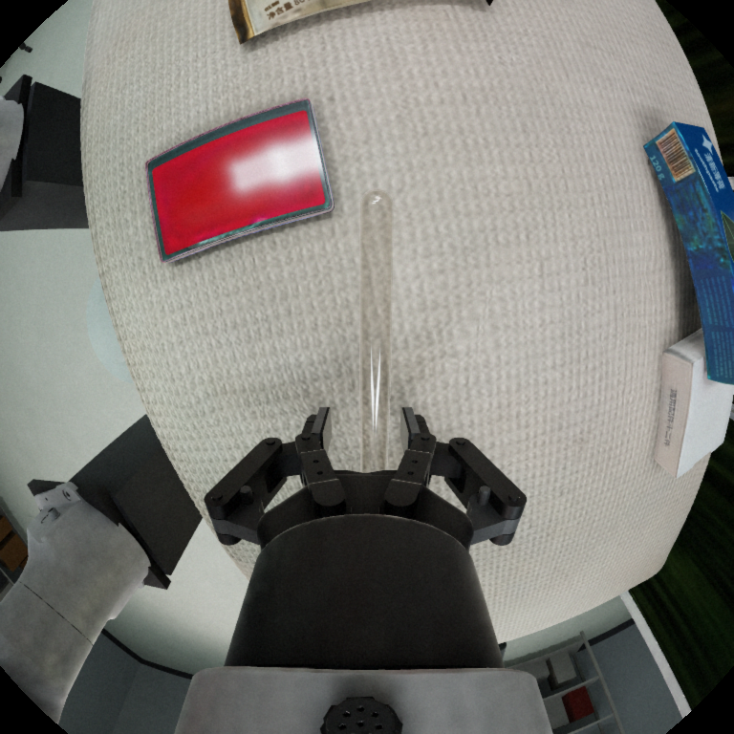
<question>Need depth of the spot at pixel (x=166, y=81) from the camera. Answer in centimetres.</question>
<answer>roughly 15cm</answer>
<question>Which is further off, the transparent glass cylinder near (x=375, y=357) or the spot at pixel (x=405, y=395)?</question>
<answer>the spot at pixel (x=405, y=395)</answer>
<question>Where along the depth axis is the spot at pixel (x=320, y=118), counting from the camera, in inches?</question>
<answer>roughly 6in</answer>
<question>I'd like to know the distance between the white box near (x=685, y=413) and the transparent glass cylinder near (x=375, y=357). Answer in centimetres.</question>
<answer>roughly 28cm</answer>
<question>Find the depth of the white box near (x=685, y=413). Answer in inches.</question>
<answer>roughly 7in</answer>
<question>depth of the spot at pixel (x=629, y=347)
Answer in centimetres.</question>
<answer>roughly 21cm</answer>
